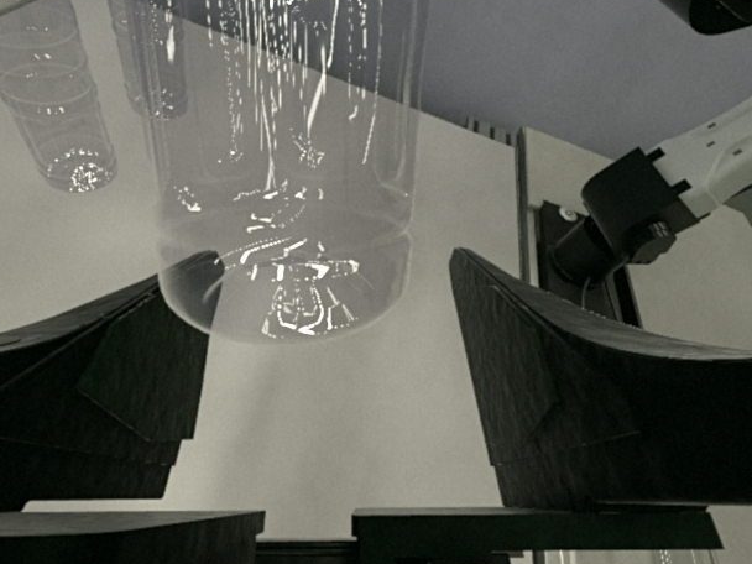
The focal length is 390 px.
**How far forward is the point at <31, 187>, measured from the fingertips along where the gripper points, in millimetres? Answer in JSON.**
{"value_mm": 169}

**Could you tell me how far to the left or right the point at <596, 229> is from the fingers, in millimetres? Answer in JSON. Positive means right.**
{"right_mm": 264}

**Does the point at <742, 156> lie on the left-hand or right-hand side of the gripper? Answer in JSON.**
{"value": "right"}

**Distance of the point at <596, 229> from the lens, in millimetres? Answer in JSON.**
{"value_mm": 413}

